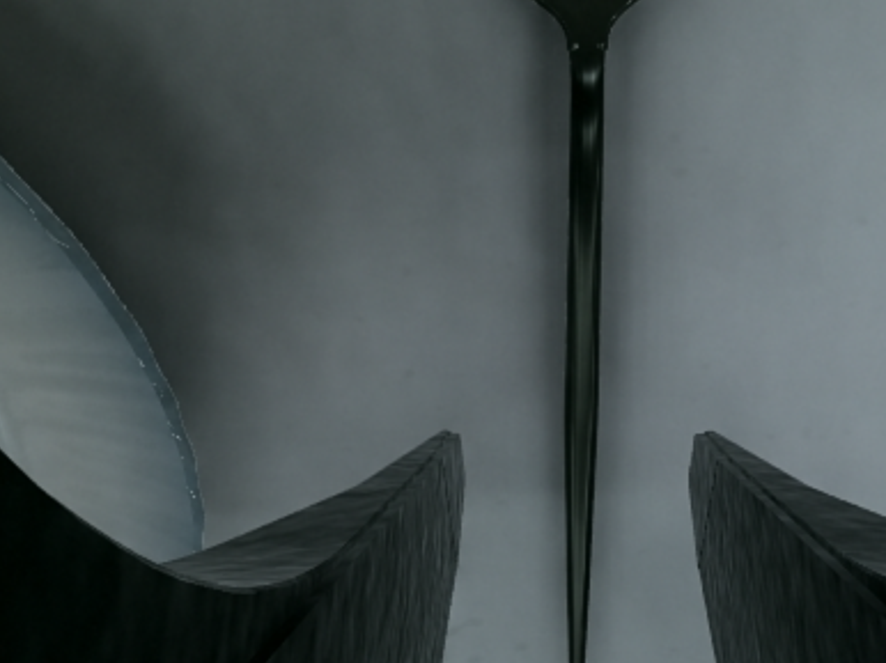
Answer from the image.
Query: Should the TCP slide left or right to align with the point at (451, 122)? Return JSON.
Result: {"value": "left"}
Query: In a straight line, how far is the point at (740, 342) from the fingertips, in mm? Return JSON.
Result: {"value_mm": 53}
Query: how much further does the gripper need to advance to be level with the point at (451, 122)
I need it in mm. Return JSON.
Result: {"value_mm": 42}
